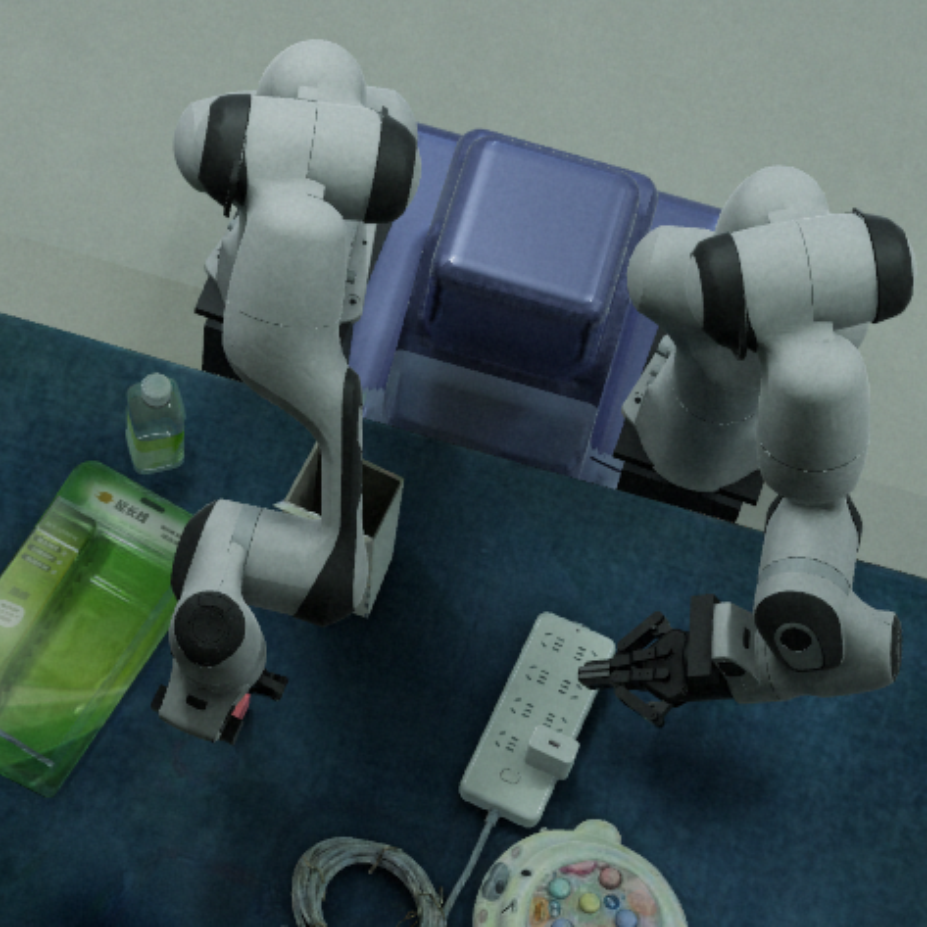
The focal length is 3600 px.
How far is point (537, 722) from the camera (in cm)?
386.3
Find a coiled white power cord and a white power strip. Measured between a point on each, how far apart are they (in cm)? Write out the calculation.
Coiled white power cord: pixel (320, 878), depth ≈ 377.8 cm
White power strip: pixel (530, 700), depth ≈ 387.4 cm
Offset across the image ≈ 28.4 cm
Depth offset = 387.4 - 377.8 = 9.6 cm
Straight-line distance = sqrt(offset across the image^2 + depth offset^2) = sqrt(28.4^2 + 9.6^2) = 30.0 cm
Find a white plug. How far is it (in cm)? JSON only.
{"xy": [551, 745], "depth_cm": 379.8}
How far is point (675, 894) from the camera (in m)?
3.798
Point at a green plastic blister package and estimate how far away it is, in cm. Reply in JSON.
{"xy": [97, 630], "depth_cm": 385.4}
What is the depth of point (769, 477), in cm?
348.0
